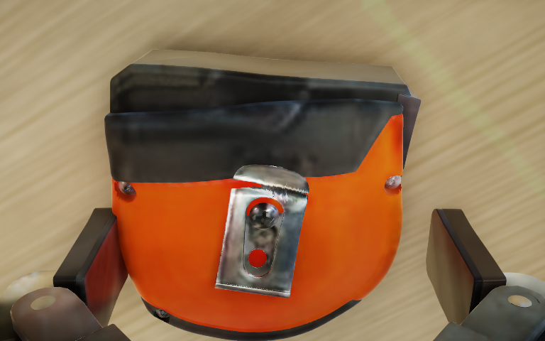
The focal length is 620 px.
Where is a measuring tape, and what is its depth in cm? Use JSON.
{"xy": [295, 154], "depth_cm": 15.2}
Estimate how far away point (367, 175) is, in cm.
15.5
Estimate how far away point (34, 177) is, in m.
0.20
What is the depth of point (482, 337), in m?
0.11
